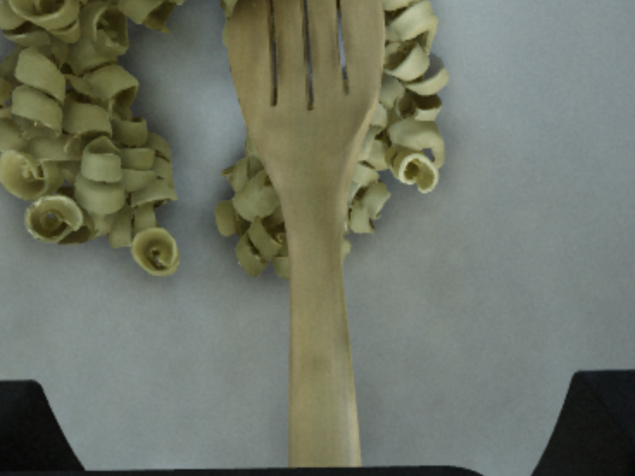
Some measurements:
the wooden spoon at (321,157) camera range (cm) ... 18.6
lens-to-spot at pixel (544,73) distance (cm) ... 16.5
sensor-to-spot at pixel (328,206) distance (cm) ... 18.0
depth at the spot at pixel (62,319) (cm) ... 21.9
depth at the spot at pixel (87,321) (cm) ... 22.4
